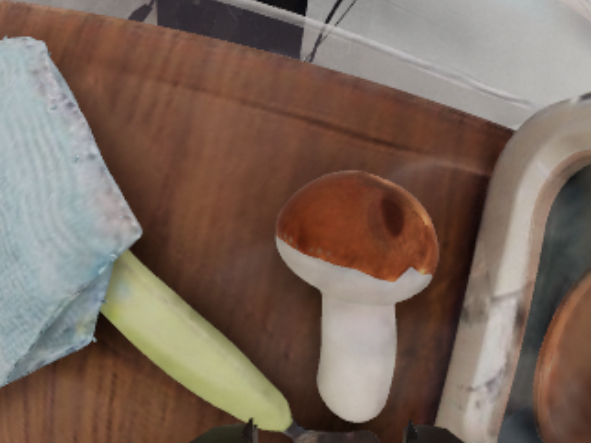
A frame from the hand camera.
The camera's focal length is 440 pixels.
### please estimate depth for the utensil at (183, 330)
Roughly 0.129 m.

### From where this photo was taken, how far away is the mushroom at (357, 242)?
Roughly 0.106 m.

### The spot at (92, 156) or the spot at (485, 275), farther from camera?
The spot at (485, 275).

